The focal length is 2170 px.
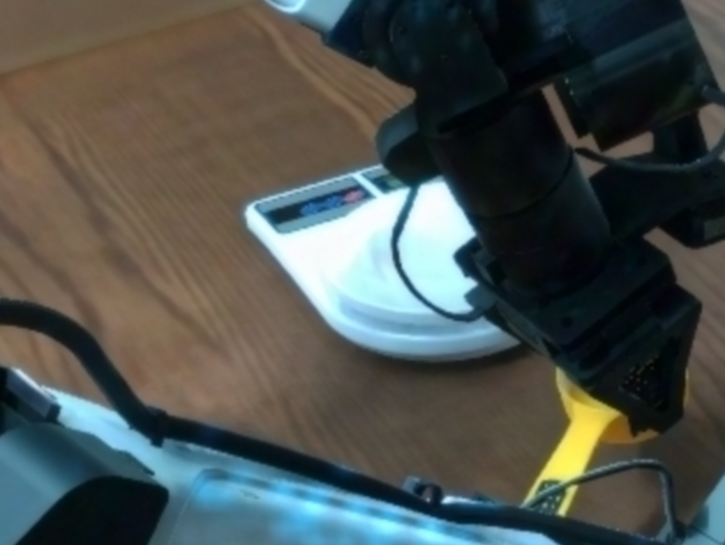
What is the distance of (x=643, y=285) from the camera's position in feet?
3.20

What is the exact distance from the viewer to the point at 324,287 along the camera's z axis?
4.122 feet

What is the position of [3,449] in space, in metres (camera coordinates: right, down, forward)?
(-0.071, 0.035, 0.427)

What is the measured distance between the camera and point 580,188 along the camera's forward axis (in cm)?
97.2

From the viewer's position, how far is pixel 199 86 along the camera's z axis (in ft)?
5.05

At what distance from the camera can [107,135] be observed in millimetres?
1493

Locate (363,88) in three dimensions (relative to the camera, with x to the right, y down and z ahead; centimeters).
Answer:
(0.1, -12.7, 151.2)

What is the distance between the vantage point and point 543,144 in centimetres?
94.7

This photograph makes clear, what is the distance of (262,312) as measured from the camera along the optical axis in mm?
1284

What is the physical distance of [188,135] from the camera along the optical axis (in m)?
1.48

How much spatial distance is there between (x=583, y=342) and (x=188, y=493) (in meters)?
0.53

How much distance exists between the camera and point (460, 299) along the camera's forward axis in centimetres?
120.4

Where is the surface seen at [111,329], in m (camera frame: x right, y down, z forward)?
(-0.148, 0.034, 1.286)
